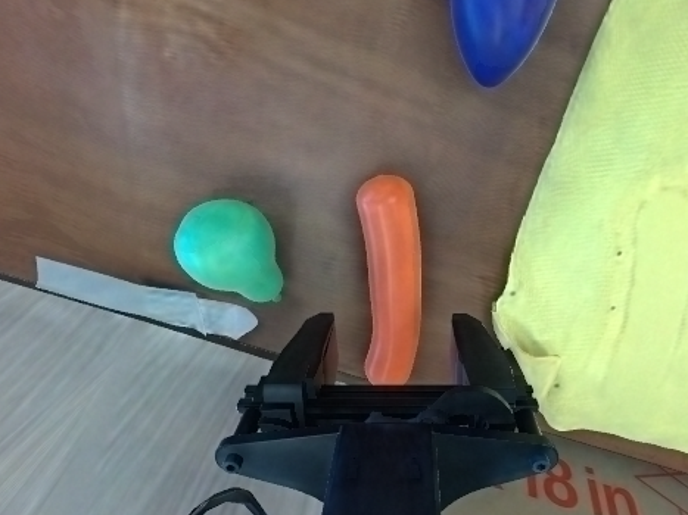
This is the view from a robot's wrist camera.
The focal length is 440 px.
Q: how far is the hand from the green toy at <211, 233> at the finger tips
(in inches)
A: 3.3 in
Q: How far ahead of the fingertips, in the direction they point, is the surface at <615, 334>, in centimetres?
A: 4.2 cm
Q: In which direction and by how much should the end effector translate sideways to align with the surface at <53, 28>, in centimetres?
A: left: 13.6 cm
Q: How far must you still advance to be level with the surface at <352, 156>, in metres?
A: 0.046 m
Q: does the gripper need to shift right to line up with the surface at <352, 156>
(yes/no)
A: no
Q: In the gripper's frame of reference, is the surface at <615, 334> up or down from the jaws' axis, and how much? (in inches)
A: down: 1.1 in
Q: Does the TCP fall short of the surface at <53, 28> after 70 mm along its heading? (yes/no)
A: no
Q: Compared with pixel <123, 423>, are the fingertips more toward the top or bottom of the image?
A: top
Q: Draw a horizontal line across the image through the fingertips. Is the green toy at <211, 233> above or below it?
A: above
